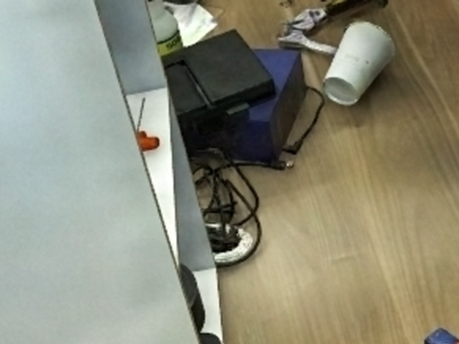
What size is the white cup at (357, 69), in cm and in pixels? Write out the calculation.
Physical size ≈ 12.8 cm
Edge pixels: (343, 103), (376, 25)
Size in pixels = sqrt((376 - 343)^2 + (103 - 25)^2) = 85 px
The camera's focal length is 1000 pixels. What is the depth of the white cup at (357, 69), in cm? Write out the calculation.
Distance = focal length * physical size / size in pixels = 1000 * 12.8 / 85 = 150.6 cm
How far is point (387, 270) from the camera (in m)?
1.30
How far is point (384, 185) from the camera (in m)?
1.42
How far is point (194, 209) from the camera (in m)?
1.27
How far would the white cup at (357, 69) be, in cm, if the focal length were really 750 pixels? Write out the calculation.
Distance = focal length * physical size / size in pixels = 750 * 12.8 / 85 = 112.9 cm
